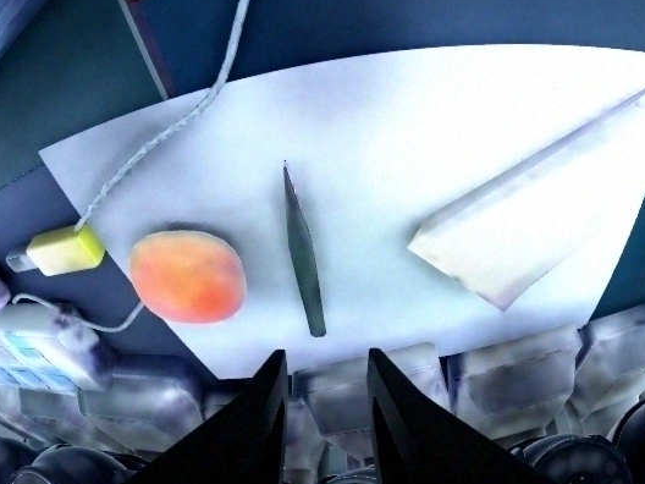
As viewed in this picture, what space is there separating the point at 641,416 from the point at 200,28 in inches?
13.73

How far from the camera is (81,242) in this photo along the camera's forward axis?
0.162 m

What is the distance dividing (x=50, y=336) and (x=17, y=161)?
0.376 feet

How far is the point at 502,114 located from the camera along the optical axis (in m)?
0.135

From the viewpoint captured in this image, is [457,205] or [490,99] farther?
[457,205]

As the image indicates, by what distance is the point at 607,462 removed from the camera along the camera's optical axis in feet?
0.457

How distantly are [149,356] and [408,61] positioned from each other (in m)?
0.261

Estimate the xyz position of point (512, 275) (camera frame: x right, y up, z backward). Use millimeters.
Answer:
(98, -17, -178)

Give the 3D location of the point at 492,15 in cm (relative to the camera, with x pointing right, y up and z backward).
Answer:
(6.0, 8.2, -11.0)

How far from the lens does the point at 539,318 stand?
23.9 centimetres

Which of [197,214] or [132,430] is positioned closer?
[197,214]

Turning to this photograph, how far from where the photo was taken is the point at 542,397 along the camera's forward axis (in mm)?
227

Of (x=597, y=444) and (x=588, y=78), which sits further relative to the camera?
(x=597, y=444)

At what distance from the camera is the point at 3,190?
0.151 m

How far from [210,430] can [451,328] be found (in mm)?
210

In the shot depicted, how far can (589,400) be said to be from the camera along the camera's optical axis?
0.268 meters

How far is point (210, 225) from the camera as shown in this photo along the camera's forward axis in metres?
0.173
